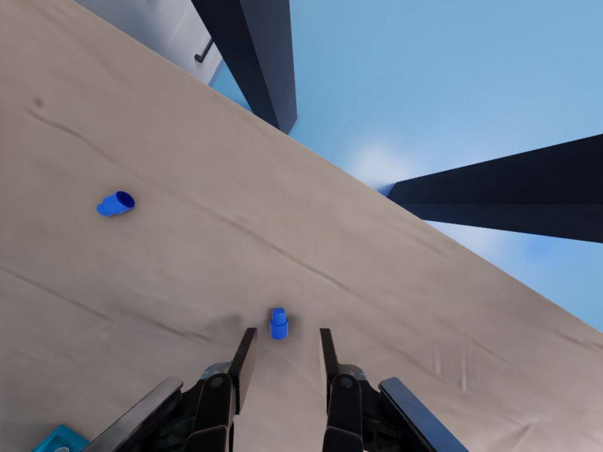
Q: Depth of pixel column 290, row 115 from the viewer, in centimetres? Round it. Tell me briefly.
A: In this image, the depth of pixel column 290, row 115 is roughly 72 cm.
Q: Find the distance between pixel column 483, row 207 and the camera. [centimetres] Round it. Tell me briefly.
A: The depth of pixel column 483, row 207 is 39 cm.
Q: 20 cm: is pixel column 594, row 155 farther than that from the camera? Reply YES or NO.
A: YES
